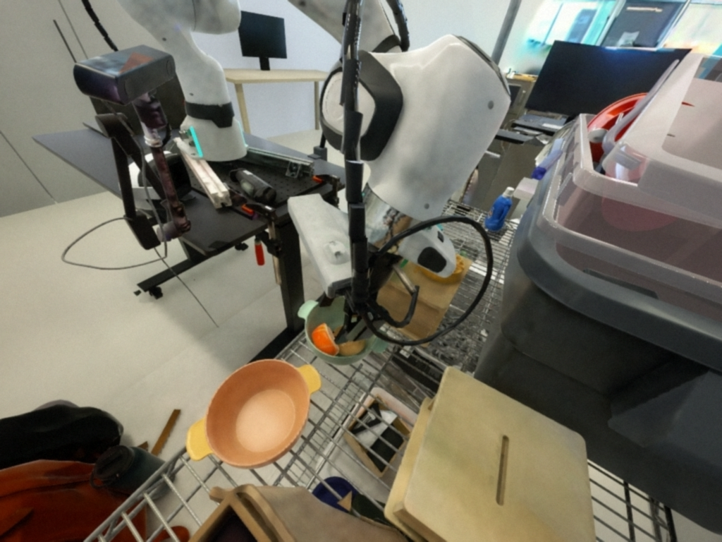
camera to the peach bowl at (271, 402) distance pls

349mm

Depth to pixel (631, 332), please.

188mm

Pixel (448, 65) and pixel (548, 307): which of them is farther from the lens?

pixel (548, 307)

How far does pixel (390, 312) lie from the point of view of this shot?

459mm

